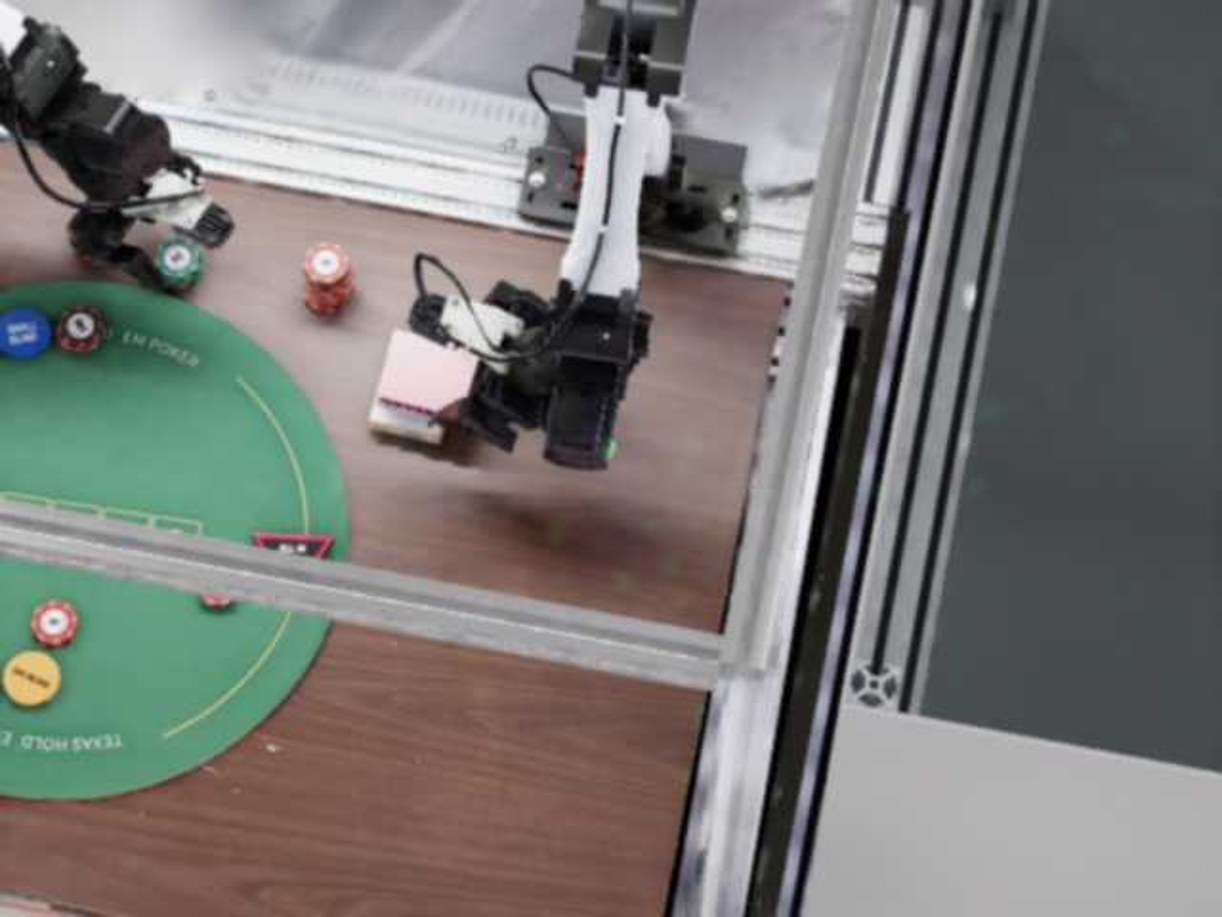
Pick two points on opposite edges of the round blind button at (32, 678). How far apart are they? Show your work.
Physical size ≈ 4.9 cm
Edge pixels: (32, 651), (32, 706)
Size in the image = 706 - 651 = 55 px
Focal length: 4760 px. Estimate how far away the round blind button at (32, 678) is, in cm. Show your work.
Distance = focal length · physical size / size in the image = 4760 · 4.9 / 55 = 424.1 cm
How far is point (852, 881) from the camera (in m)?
3.401
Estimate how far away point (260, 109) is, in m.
4.345
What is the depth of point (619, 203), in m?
3.920
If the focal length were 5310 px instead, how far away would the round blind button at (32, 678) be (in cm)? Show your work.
Distance = focal length · physical size / size in the image = 5310 · 4.9 / 55 = 473.1 cm
